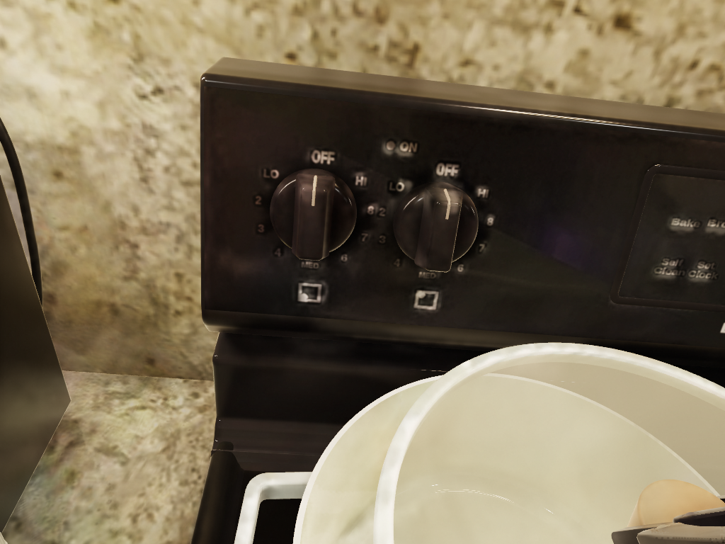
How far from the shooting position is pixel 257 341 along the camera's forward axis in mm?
409

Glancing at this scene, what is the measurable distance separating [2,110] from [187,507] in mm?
341

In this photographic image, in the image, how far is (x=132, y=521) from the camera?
1.440 ft

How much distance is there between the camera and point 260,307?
342mm

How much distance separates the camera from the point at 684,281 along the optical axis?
349 millimetres

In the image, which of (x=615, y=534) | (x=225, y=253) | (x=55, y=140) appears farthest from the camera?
(x=55, y=140)

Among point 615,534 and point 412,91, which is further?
point 412,91

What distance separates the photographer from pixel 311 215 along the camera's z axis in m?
0.292

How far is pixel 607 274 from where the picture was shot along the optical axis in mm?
344

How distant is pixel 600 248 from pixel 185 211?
1.035ft

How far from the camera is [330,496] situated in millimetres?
321

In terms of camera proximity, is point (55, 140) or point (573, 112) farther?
point (55, 140)

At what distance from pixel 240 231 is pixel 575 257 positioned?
208mm

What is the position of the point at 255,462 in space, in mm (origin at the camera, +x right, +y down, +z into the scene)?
(-84, 150, 423)

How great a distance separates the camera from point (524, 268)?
34.0cm

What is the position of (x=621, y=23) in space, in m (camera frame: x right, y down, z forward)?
(0.174, -0.167, 0.362)

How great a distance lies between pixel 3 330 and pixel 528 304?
36.7 centimetres
